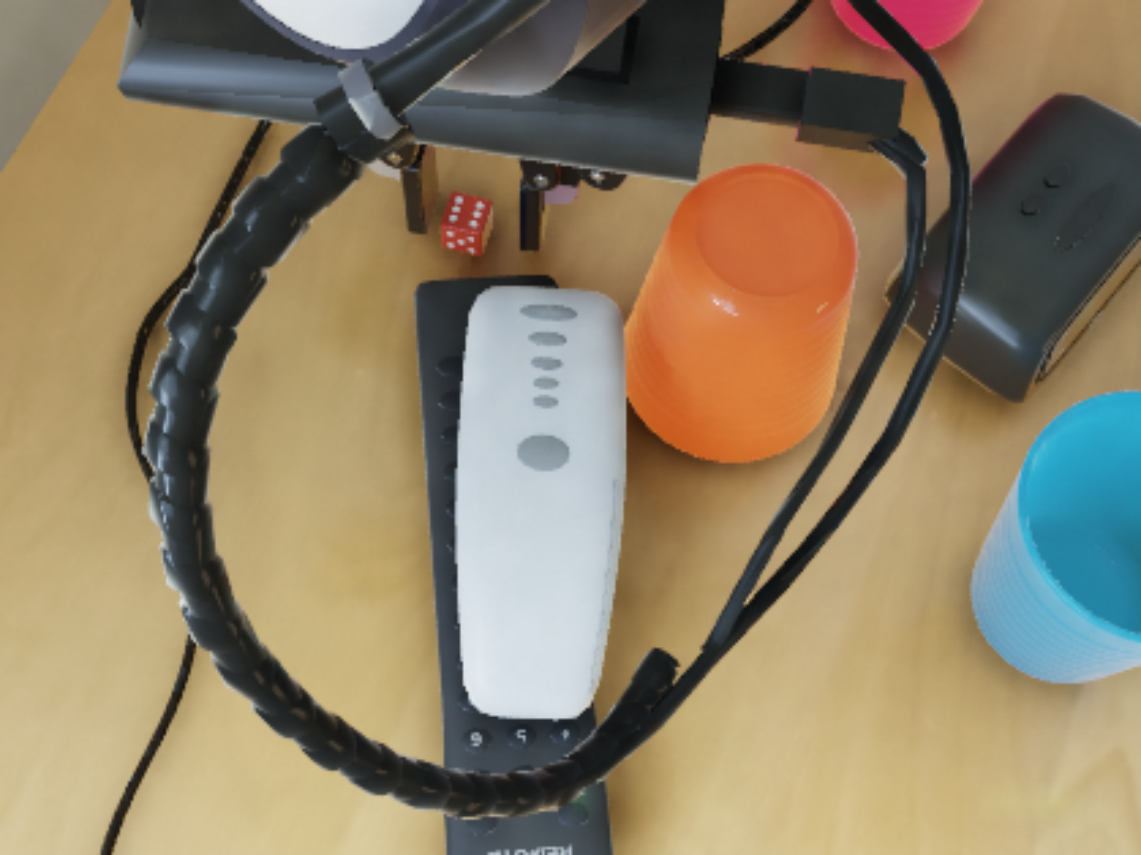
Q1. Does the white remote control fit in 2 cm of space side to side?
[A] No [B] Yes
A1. A

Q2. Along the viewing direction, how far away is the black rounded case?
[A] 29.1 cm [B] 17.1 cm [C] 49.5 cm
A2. C

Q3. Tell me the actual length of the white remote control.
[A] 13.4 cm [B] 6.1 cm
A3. A

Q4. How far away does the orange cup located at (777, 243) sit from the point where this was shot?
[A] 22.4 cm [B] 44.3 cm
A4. B

